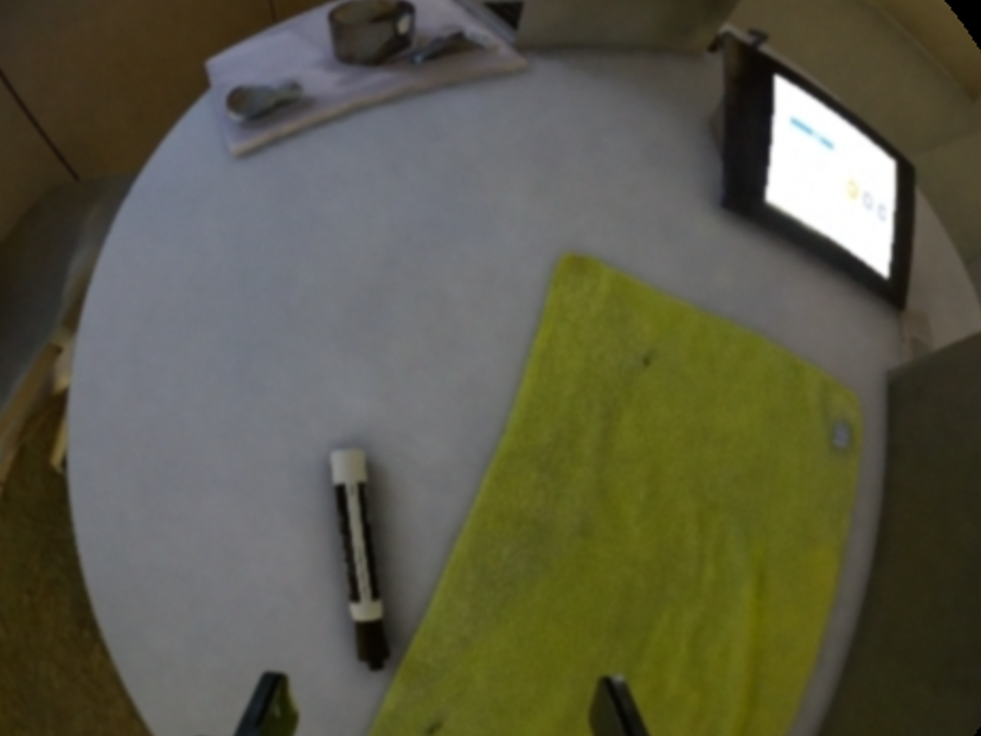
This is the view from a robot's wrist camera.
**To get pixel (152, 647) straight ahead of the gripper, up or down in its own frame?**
down

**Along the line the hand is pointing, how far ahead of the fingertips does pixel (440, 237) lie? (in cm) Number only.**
21

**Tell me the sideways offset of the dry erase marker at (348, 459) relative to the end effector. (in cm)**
left by 5

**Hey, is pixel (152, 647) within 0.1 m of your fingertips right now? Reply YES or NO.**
NO.

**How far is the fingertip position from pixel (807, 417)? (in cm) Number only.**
33

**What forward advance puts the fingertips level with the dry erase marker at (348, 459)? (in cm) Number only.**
12

